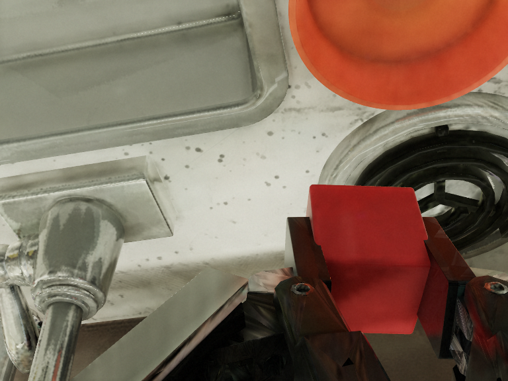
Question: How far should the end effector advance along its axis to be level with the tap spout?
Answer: Roughly 74 mm

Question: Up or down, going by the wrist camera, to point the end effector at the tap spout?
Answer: Down

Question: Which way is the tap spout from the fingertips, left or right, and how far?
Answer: Left: 122 mm

